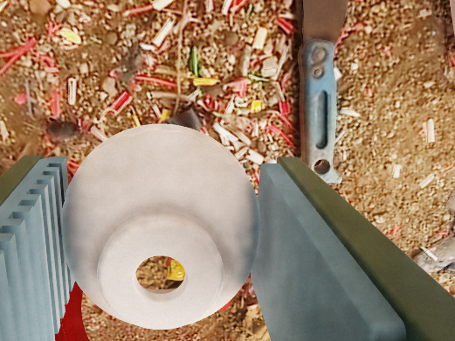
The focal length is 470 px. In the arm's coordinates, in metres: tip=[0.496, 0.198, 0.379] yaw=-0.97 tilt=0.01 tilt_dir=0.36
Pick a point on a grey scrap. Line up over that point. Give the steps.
Grey scrap: pixel (451, 254)
Spot straight below the gripper: (160, 69)
Error right in the image: about 0.248 m
Error up in the image: about -0.151 m
Image right, in the arm's axes = (cos(yaw), sin(yaw)) = (cos(-0.97), sin(-0.97)) = (0.565, -0.825)
Image up, in the arm's axes = (-sin(yaw), cos(yaw)) = (0.825, 0.565)
Move = error right * image right + error up * image up = 0.248 * (0.565, -0.825) + (-0.151) * (0.825, 0.565) = (0.016, -0.290) m
Target = tip + move = (0.496, 0.198) + (0.016, -0.290) = (0.512, -0.092) m
Distance to move = sqrt(0.016^2 + (-0.290)^2) = 0.290 m
Lined up before the move (within 0.02 m)? 0.290 >= 0.02, so no
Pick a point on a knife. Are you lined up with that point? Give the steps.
Knife: pixel (317, 61)
Spot straight below the gripper: (160, 69)
Error right in the image: about 0.109 m
Error up in the image: about 0.007 m
Image right, in the arm's axes = (cos(yaw), sin(yaw)) = (cos(-0.97), sin(-0.97)) = (0.565, -0.825)
Image up, in the arm's axes = (-sin(yaw), cos(yaw)) = (0.825, 0.565)
Move = error right * image right + error up * image up = 0.109 * (0.565, -0.825) + 0.007 * (0.825, 0.565) = (0.067, -0.086) m
Target = tip + move = (0.496, 0.198) + (0.067, -0.086) = (0.563, 0.112) m
Distance to move = sqrt(0.067^2 + (-0.086)^2) = 0.109 m
Lined up (within 0.02 m)? 0.109 >= 0.02, so no
